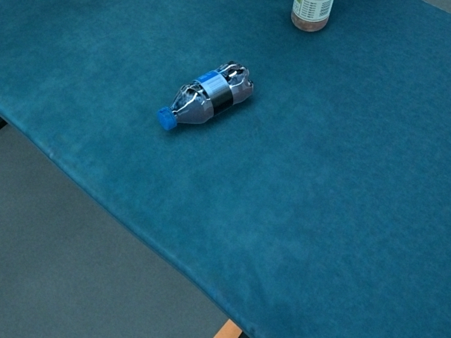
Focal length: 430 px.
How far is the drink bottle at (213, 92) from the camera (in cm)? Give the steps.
Actual size ≈ 12.6 cm
Endpoints: (173, 114), (249, 73)
Size in the image = √((249 - 173)² + (114 - 73)²) = 86 px
Distance from the camera = focal length × actual size / size in the image = 430 × 12.6 / 86 = 63.0 cm
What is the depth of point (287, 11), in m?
0.779
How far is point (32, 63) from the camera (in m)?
0.681
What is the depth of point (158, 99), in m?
0.657
